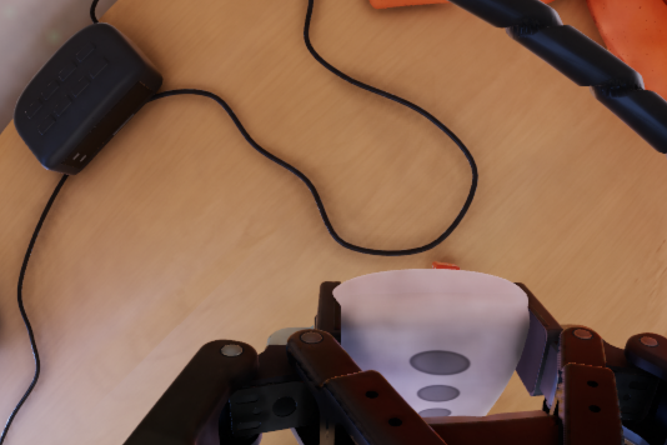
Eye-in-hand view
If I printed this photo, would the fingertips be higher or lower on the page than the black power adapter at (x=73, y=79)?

lower

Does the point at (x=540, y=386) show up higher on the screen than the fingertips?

no

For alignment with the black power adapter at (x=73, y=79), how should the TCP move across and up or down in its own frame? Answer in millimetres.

185 millimetres to the left, 77 millimetres up

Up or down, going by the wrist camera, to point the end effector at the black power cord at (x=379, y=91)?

up

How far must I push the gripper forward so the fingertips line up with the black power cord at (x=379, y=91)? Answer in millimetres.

160 millimetres

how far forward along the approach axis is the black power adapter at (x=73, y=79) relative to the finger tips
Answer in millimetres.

136 millimetres

